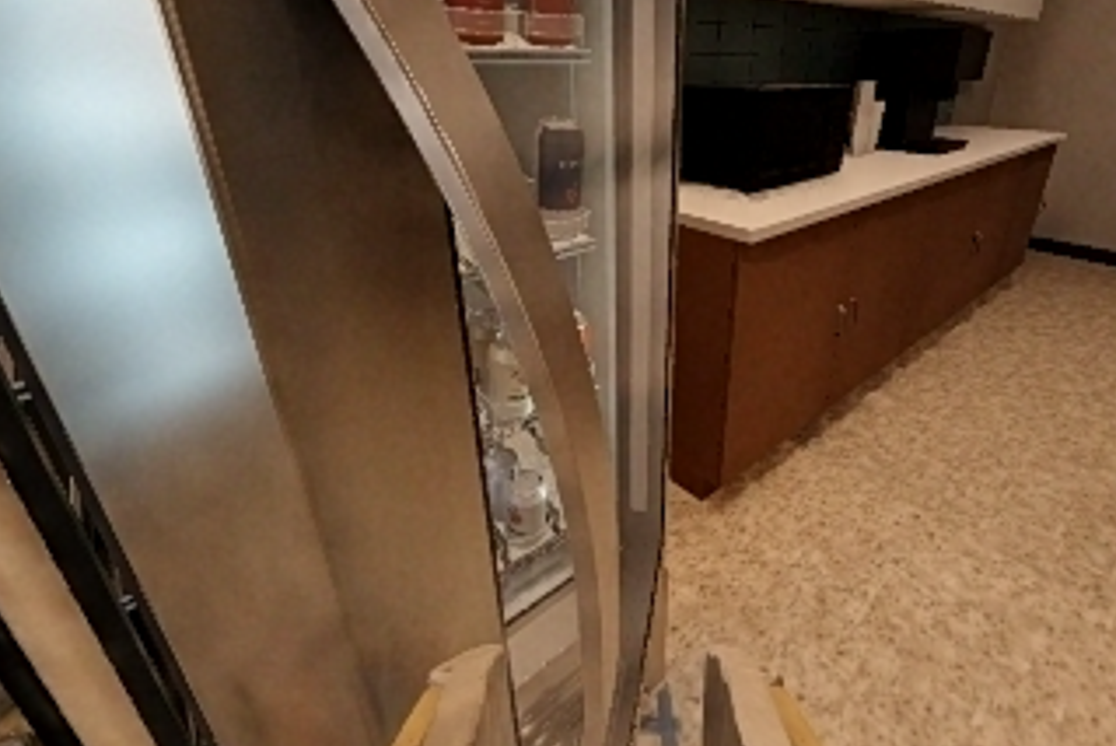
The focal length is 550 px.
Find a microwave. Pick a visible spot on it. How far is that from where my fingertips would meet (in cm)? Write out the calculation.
Where the fingertips would meet: at (606, 676), depth ~ 13.6 cm
Microwave: at (809, 134), depth ~ 173.2 cm
Forward = object depth - fingertip depth = 173.2 - 13.6 = 159.6 cm
Right of the fingertips ~ 57.2 cm
Down from the fingertips ~ -60.4 cm
Straight-line distance = sqrt(forward**2 + right**2 + down**2) = sqrt(159.6**2 + 57.2**2 + (-60.4)**2) = 180.0 cm
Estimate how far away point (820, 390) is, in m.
1.938
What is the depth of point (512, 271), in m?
0.094
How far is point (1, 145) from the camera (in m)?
0.079
